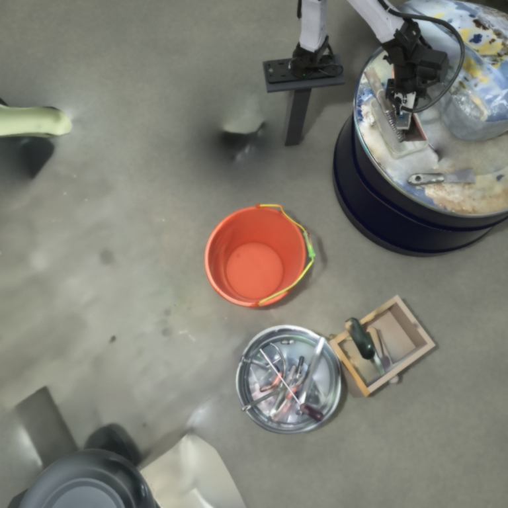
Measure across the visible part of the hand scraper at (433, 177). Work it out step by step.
True size ≈ 19.0 cm
Edge pixels: (406, 179), (474, 175)
Size in pixels = sqrt((474 - 406)^2 + (179 - 175)^2) = 68 px
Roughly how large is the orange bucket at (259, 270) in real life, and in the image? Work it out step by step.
True size ≈ 31.9 cm
Edge pixels: (219, 294), (290, 218)
Size in pixels = sqrt((290 - 219)^2 + (294 - 218)^2) = 104 px
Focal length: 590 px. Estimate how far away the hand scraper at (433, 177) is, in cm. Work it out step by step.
Depth = focal length * true size / size in pixels = 590 * 19.0 / 68 = 164.9 cm
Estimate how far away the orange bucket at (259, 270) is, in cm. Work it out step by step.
Depth = focal length * true size / size in pixels = 590 * 31.9 / 104 = 181.0 cm
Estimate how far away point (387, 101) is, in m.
1.609
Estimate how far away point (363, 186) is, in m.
1.764
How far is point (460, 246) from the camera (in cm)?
188.8
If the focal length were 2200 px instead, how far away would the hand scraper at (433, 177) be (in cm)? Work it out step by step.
Depth = focal length * true size / size in pixels = 2200 * 19.0 / 68 = 614.7 cm
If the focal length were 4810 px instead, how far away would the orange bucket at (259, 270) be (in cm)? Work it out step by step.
Depth = focal length * true size / size in pixels = 4810 * 31.9 / 104 = 1475.4 cm
